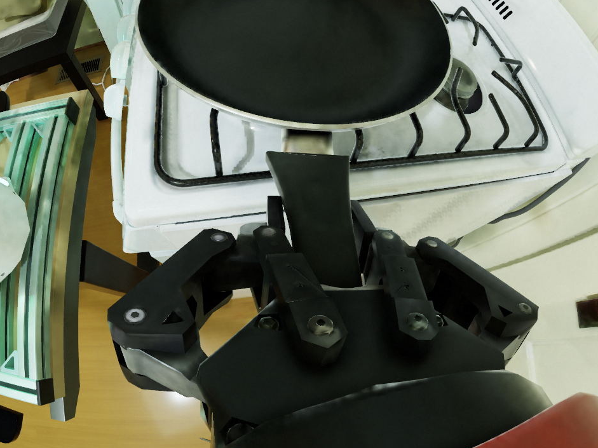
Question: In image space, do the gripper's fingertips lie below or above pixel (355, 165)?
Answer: The gripper's fingertips appear below pixel (355, 165) in the picture.

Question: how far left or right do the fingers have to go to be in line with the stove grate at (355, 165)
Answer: For the stove grate at (355, 165): 5.5 centimeters right.

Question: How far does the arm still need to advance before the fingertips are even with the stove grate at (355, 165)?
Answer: Still 10.6 centimeters.

